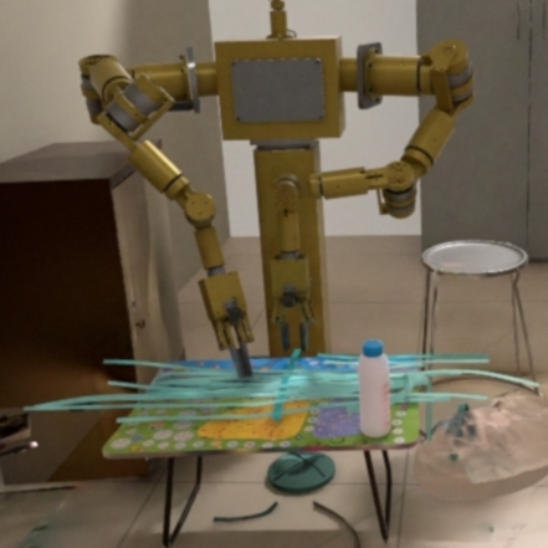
### Let me know the depth of the metal stool at (472, 264). Roughly is fine.
Relative to the camera, the metal stool at (472, 264) sits at a depth of 2.0 meters.

### Verify: the white plastic bottle at (374, 368) has smaller depth from the camera than the clear plastic bag at (492, 435). (yes/no)
yes

### Between the spot at (139, 160) and the spot at (319, 346), which is at greater depth?
Comparing how far the spot at (139, 160) and the spot at (319, 346) are from the camera, the farther is the spot at (319, 346).

### Identify the one closer to the camera: the spot at (150, 119) or the spot at (425, 190).
Between the spot at (150, 119) and the spot at (425, 190), the one closer to the camera is the spot at (150, 119).

